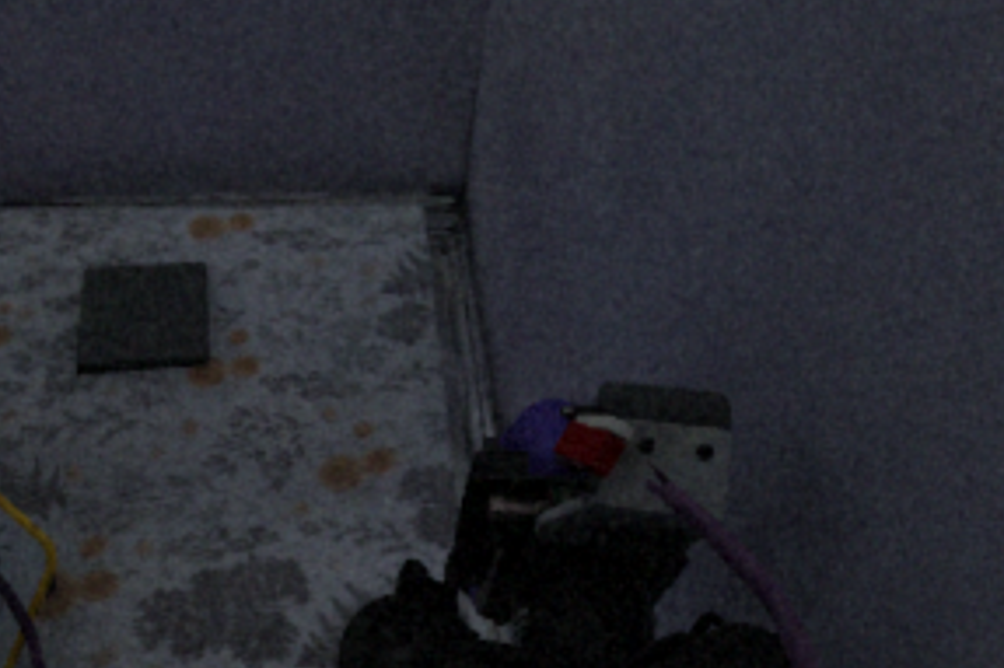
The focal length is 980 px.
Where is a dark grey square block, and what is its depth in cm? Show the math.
Location: (162, 327)
Opposite edges: (80, 321), (209, 313)
Apparent size = √((209 - 80)² + (321 - 313)²) = 129 px
Physical size ≈ 13.1 cm
Distance from the camera = focal length · physical size / apparent size = 980 · 13.1 / 129 = 99.5 cm
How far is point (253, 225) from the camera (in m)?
1.125
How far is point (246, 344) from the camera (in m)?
1.029
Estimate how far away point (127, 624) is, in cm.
85.1
